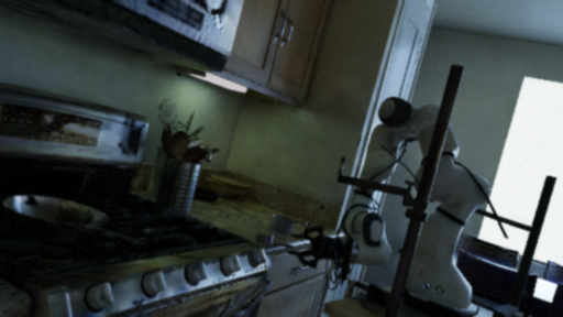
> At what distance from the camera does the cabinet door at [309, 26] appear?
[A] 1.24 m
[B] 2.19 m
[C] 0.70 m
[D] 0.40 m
B
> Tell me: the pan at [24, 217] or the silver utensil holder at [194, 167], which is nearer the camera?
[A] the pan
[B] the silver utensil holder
A
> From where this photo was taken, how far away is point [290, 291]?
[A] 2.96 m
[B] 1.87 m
B
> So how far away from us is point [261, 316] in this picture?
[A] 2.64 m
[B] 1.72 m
B
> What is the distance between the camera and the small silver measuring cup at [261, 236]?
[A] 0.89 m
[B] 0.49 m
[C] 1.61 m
C
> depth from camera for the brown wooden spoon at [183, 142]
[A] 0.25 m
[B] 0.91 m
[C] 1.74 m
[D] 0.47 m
C
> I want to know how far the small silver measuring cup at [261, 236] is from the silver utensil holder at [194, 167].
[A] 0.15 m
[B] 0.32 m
B
